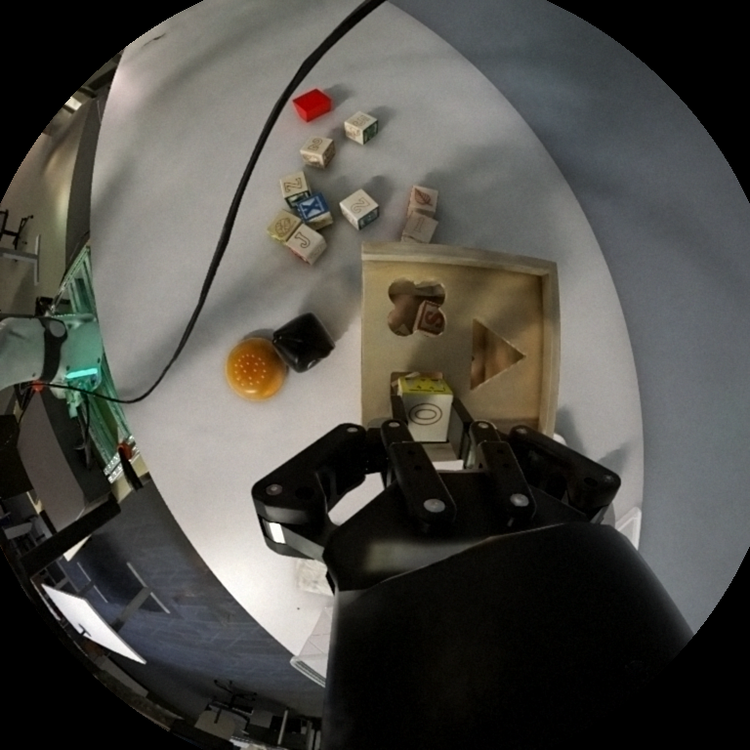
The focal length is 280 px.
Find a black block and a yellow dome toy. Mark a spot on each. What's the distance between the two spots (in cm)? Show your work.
Black block: pixel (313, 342), depth ≈ 26.2 cm
Yellow dome toy: pixel (264, 379), depth ≈ 29.5 cm
Gap across the image ≈ 7.3 cm
Depth gap = 29.5 - 26.2 = 3.3 cm
Total distance = √(gap across the image² + depth gap²) = √(7.3² + 3.3²) = 8.0 cm
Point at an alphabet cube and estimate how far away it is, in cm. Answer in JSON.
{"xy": [289, 224], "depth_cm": 26.7}
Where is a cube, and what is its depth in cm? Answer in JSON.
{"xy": [423, 224], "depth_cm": 26.8}
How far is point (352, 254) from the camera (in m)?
0.30
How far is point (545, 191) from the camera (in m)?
0.29
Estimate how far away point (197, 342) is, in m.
0.31
